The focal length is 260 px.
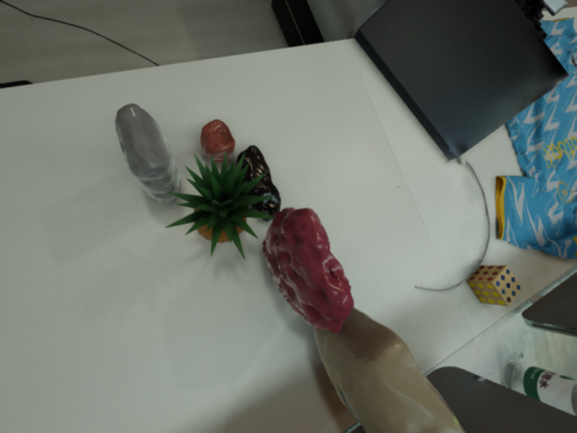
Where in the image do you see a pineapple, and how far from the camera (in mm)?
(231,213), 283 mm

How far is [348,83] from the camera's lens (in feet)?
1.885

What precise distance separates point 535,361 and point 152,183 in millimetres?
833

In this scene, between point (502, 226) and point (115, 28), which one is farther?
point (115, 28)

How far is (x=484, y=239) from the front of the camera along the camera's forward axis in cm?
60.2

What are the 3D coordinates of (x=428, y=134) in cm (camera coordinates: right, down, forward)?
(32.5, -18.9, 61.2)

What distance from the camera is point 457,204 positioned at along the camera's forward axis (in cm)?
59.8

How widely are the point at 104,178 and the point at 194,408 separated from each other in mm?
373

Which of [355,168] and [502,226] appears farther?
[502,226]

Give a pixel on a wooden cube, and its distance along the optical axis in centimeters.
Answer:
[501, 288], 51.5 centimeters

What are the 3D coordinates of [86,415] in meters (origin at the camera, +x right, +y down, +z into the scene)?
(-0.271, 0.266, 0.354)

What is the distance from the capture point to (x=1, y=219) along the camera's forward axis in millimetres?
367

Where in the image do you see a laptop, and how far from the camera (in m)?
(463,91), 0.566 m

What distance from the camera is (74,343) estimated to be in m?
0.364

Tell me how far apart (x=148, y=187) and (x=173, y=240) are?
0.117m

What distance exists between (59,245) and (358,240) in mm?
484

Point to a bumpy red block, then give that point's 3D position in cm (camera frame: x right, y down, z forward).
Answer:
(306, 275), at (1.9, 6.2, 27.6)

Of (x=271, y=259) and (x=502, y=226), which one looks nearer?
(x=271, y=259)

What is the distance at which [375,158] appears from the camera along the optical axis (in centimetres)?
55.9

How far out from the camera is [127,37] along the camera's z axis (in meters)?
1.216

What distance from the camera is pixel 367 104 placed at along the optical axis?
57.8cm

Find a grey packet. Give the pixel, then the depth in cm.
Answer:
(141, 132), 27.5 cm
